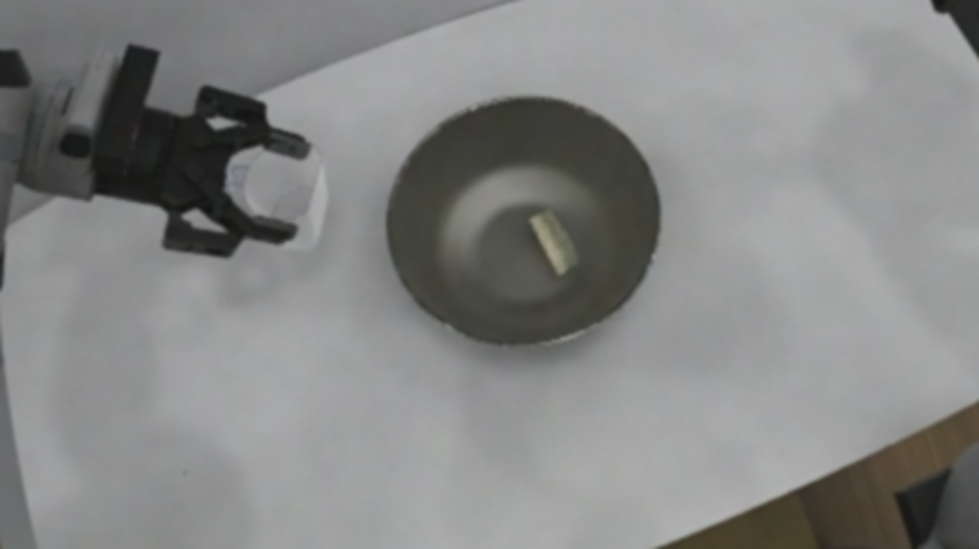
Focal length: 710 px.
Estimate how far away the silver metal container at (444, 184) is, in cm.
56.8
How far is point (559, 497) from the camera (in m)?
0.591
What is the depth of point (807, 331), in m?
0.611
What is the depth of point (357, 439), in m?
0.604
